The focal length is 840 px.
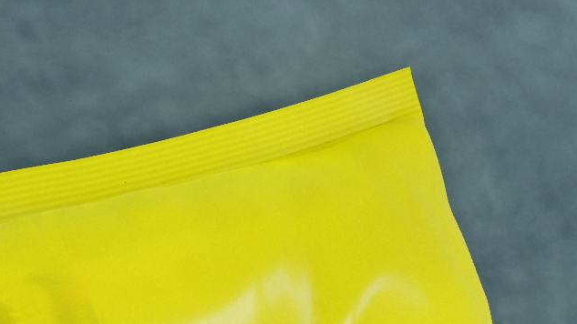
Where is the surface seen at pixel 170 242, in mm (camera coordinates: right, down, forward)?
(-20, 14, 145)

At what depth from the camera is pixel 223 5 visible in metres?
0.234

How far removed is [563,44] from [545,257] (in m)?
0.073

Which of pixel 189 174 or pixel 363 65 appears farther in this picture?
pixel 363 65

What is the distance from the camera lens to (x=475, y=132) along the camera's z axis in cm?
24.5

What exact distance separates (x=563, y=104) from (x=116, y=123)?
137 mm

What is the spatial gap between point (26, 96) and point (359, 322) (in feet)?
0.353

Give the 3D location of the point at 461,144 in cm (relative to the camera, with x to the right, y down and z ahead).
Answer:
(5.0, -0.5, 24.2)

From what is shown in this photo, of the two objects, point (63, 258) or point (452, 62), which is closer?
point (63, 258)

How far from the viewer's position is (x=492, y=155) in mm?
244

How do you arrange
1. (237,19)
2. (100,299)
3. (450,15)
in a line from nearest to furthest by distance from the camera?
1. (100,299)
2. (237,19)
3. (450,15)

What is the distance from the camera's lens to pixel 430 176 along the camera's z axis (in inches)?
7.85

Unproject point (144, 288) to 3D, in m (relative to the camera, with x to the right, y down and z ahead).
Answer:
(-0.024, 0.021, 0.138)

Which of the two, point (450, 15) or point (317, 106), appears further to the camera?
point (450, 15)

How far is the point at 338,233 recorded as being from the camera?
15.6 centimetres

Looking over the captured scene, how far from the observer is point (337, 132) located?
0.209 metres

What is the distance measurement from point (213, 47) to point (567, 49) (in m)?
0.116

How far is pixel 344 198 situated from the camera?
16.6 centimetres

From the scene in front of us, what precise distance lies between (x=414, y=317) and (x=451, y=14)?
5.09 inches

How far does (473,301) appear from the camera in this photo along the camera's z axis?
0.174 meters

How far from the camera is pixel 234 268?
142 mm

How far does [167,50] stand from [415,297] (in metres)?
0.103

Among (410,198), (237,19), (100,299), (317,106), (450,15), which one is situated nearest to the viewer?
(100,299)
